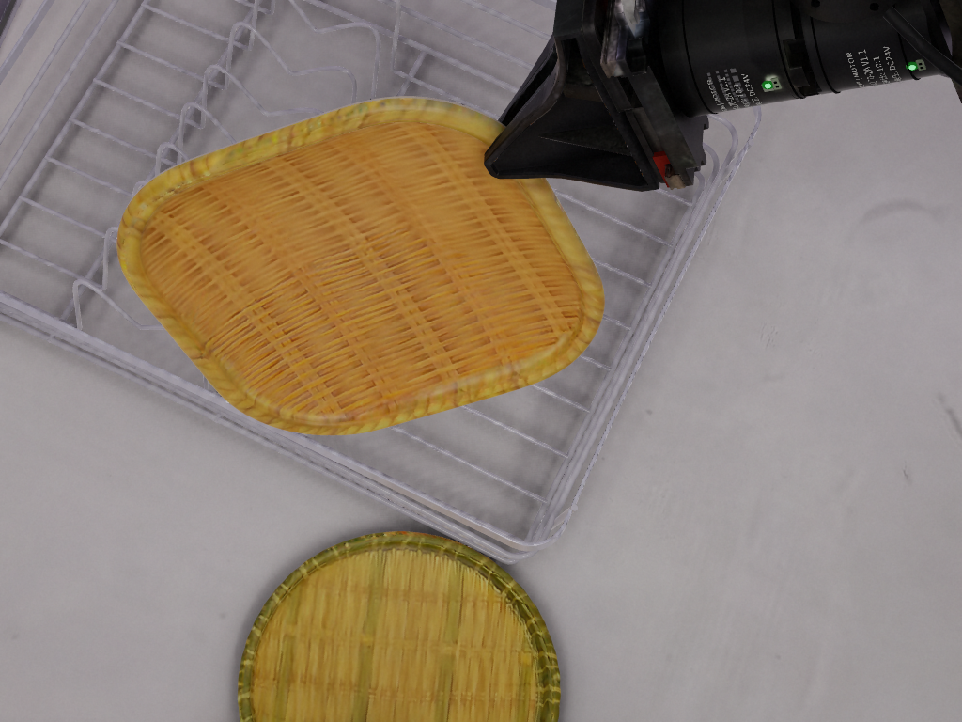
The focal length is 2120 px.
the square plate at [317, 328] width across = 20 centimeters
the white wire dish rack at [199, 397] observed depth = 118 centimeters
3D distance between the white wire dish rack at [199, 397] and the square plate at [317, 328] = 16 centimeters
